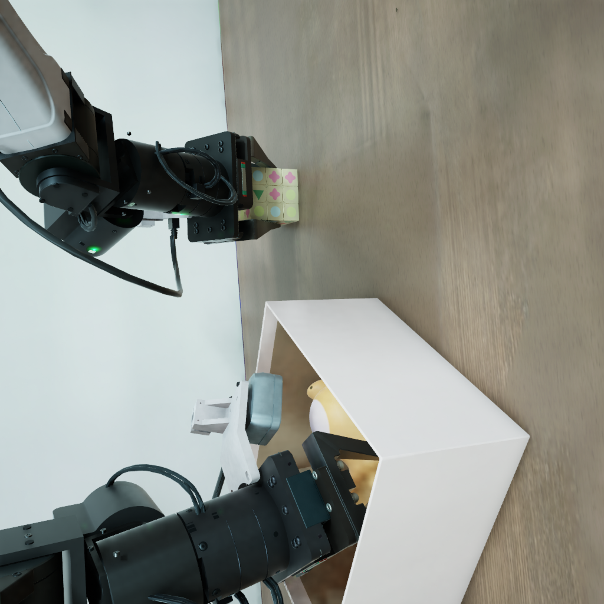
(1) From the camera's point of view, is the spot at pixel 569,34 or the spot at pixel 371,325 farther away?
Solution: spot at pixel 371,325
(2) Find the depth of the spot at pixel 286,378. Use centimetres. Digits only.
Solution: 48.2
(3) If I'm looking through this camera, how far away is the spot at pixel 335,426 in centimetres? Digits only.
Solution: 41.7
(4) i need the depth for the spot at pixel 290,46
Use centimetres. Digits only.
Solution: 62.6
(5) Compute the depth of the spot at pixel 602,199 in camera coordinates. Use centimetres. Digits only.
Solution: 28.8
